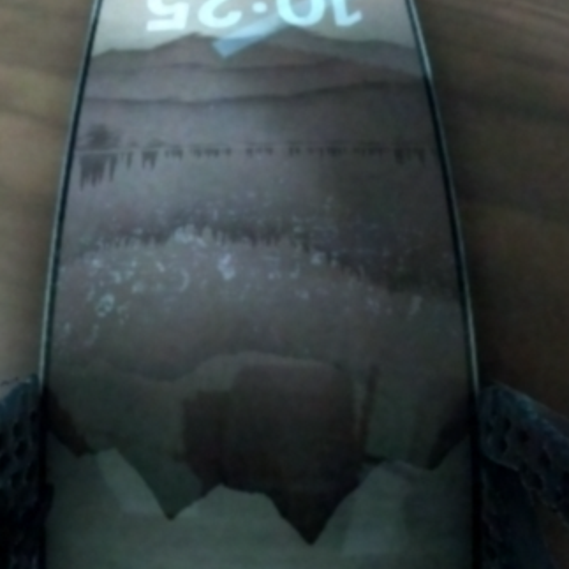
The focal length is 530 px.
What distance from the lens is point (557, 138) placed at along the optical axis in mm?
116

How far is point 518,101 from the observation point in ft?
0.389

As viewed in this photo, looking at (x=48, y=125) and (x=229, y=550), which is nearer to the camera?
(x=229, y=550)

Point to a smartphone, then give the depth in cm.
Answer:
(339, 402), 8.9 cm

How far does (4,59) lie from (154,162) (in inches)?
2.49

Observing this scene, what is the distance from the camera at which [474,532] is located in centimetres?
8.3

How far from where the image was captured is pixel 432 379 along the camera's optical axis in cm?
9.0

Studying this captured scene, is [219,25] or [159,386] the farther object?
[219,25]

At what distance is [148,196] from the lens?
3.84 inches

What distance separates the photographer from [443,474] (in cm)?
8.6

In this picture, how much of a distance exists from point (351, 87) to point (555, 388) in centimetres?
7.7

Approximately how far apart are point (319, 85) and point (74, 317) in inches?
2.65

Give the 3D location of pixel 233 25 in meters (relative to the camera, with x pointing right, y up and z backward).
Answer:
(-0.011, 0.058, -0.109)

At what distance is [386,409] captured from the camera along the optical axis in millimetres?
89

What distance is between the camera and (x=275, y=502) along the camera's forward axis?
84 mm

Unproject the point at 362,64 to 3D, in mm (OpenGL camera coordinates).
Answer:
(17, 47, -107)

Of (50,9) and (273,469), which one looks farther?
(50,9)
